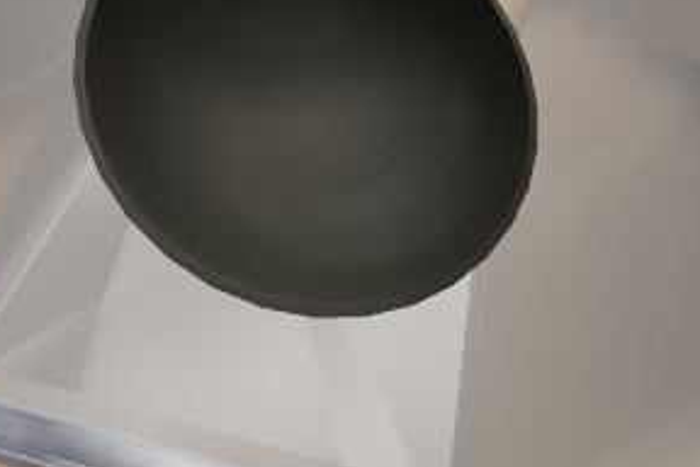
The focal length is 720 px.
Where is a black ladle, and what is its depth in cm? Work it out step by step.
Pixel: (227, 88)
Endpoints: (75, 50), (524, 54)
Span in pixels = √((524 − 75)² + (54 − 50)²) = 449 px
True span ≈ 9.5 cm
Depth = focal length × true span / span in pixels = 720 × 9.5 / 449 = 15.2 cm
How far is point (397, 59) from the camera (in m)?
0.17
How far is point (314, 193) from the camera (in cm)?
16.1
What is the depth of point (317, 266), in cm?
14.6
